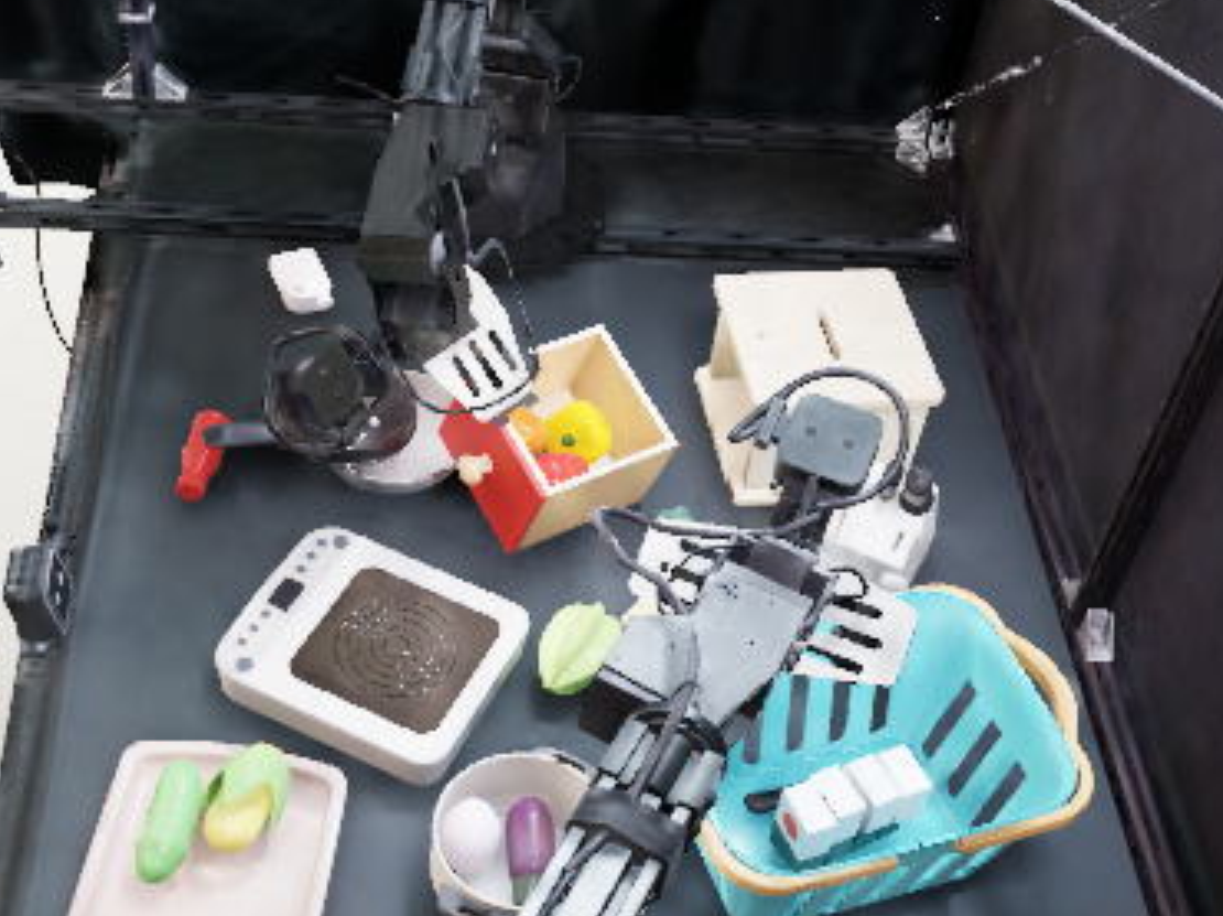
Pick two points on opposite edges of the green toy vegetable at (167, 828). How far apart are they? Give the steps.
True span ≈ 8.1 cm
Opposite edges: (149, 882), (191, 764)
Apparent span = sqrt((191 - 149)^2 + (882 - 764)^2) = 125 px
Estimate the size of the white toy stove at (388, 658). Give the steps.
True span ≈ 18.0 cm
Opposite edges: (254, 596), (485, 704)
Apparent span = sqrt((485 - 254)^2 + (704 - 596)^2) = 255 px
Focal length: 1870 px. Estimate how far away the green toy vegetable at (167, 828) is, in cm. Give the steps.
Distance = focal length * true span / apparent span = 1870 * 8.1 / 125 = 121.2 cm
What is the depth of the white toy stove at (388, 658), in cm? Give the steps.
Distance = focal length * true span / apparent span = 1870 * 18.0 / 255 = 132.0 cm
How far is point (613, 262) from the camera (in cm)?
163.3
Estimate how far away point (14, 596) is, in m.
1.26
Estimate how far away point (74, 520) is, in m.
1.37
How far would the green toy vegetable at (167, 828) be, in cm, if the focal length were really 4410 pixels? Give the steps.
Distance = focal length * true span / apparent span = 4410 * 8.1 / 125 = 285.8 cm
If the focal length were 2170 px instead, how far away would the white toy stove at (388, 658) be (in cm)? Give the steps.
Distance = focal length * true span / apparent span = 2170 * 18.0 / 255 = 153.2 cm
